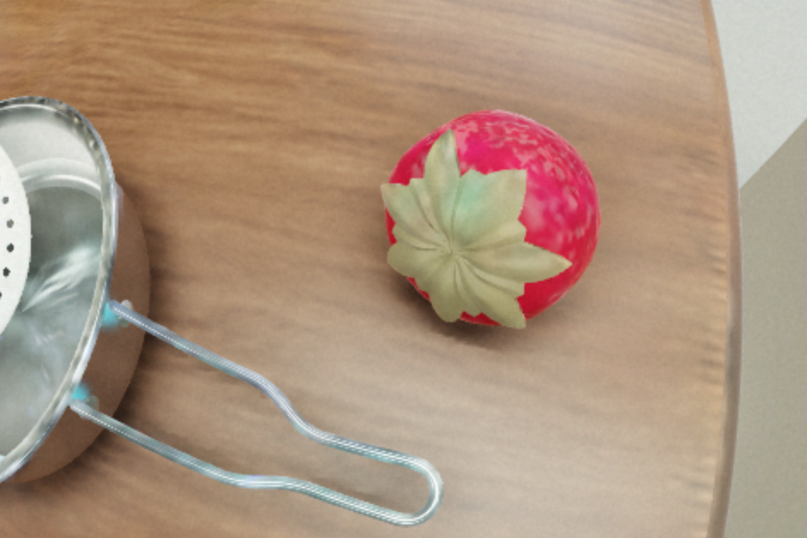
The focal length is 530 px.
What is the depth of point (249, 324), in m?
0.11
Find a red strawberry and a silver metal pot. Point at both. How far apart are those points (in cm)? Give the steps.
Red strawberry: pixel (513, 254), depth ≈ 8.2 cm
Silver metal pot: pixel (35, 410), depth ≈ 9.4 cm
Offset in the image plane ≈ 11.7 cm
Depth offset = 9.4 − 8.2 = 1.2 cm
Total distance = √(offset in the image plane² + depth offset²) = √(11.7² + 1.2²) = 11.8 cm
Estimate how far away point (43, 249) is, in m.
0.11
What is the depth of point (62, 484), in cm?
8.9
